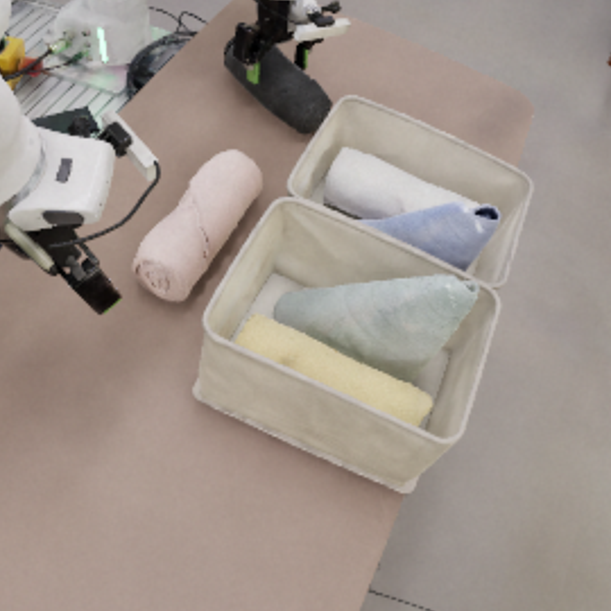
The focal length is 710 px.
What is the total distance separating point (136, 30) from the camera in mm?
1263

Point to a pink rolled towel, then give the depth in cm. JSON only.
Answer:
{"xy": [159, 268], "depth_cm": 82.6}

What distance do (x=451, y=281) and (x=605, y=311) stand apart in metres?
1.75

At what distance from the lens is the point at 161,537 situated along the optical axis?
71.3 centimetres

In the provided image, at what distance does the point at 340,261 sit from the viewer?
867mm

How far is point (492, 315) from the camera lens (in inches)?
31.67

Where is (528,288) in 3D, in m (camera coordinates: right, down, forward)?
(0.716, -0.068, 2.216)

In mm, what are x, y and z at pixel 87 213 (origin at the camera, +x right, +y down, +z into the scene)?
(-159, -70, 503)

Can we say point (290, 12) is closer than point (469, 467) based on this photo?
Yes

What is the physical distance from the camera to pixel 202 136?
3.470 ft

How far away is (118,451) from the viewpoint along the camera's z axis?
75.8cm

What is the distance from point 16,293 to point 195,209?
25.0 cm

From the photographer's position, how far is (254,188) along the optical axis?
941 millimetres

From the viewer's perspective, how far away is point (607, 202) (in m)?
2.56

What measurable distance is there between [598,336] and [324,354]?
1.68 m

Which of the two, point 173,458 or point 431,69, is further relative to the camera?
point 431,69

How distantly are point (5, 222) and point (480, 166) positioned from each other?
2.153 ft
